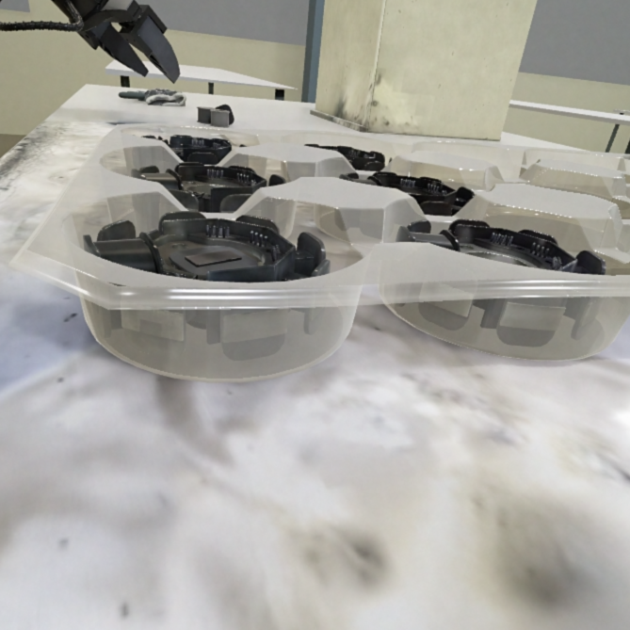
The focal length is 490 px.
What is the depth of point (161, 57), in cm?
58.3
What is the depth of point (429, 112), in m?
0.829
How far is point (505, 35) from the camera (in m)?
0.803
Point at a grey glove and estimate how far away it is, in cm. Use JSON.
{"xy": [164, 98], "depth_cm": 88.3}
